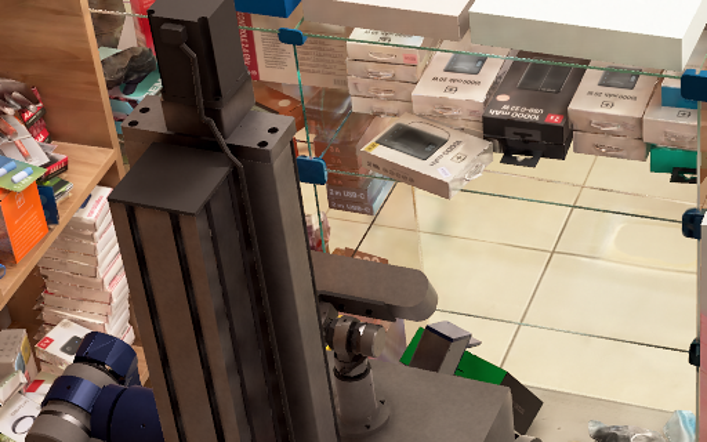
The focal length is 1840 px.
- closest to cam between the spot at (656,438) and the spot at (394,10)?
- the spot at (394,10)
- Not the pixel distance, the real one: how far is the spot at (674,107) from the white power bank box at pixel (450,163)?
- 0.28 metres
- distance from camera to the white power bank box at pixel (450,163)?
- 2.27 metres
